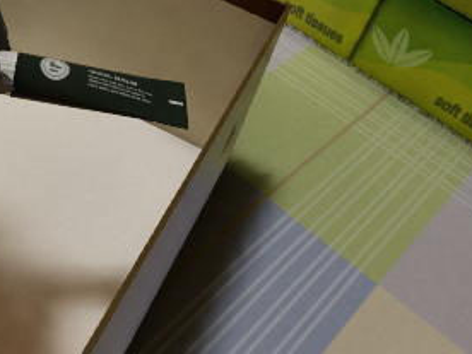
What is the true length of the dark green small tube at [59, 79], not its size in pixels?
Estimated 6.3 centimetres.
